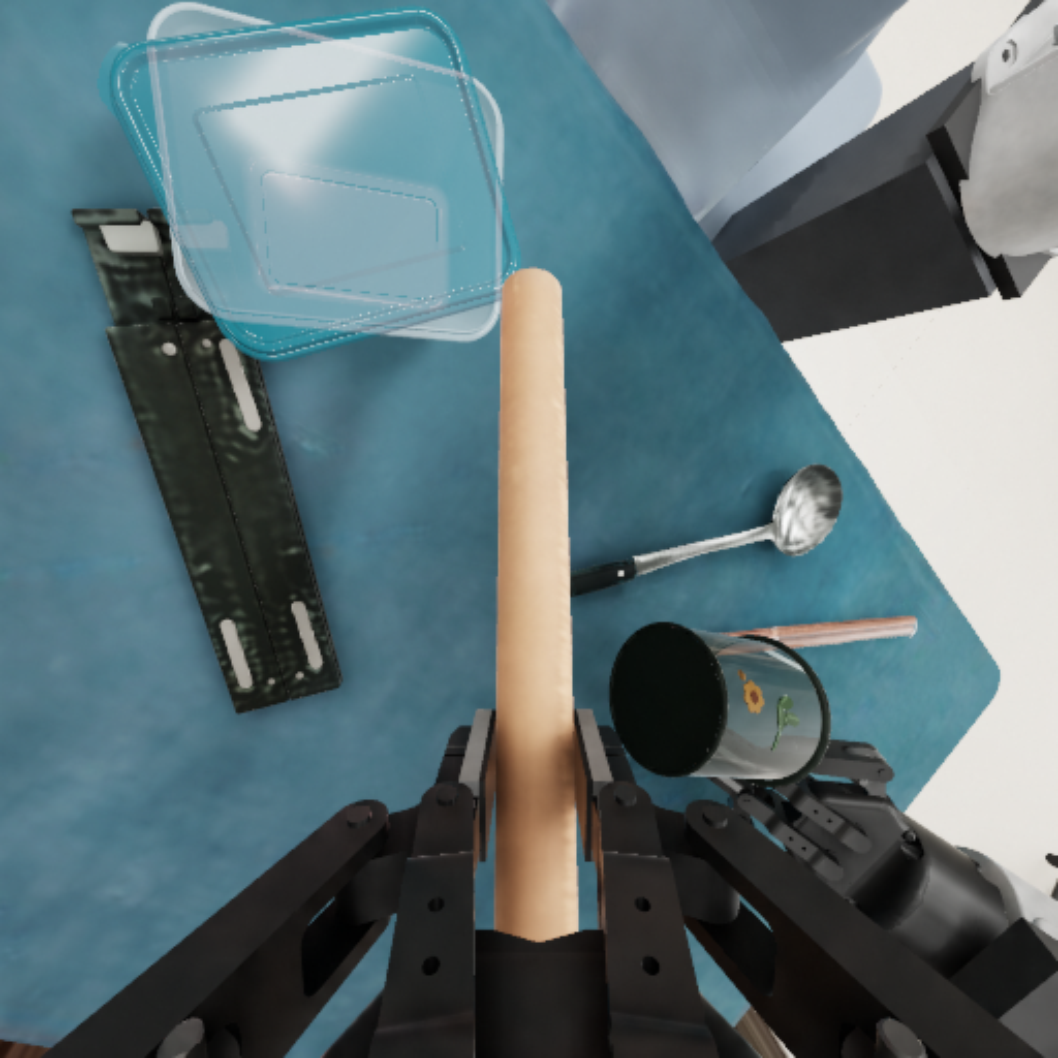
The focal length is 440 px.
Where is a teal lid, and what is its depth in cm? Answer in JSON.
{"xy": [393, 156], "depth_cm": 19.2}
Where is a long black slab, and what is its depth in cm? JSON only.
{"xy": [226, 457], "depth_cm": 24.1}
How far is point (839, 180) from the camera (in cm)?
44.6
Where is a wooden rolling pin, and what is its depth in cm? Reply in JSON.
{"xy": [532, 432], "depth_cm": 14.9}
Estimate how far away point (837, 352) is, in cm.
117.7
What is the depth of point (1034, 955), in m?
0.209
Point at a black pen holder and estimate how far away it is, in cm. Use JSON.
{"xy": [691, 724], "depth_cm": 23.4}
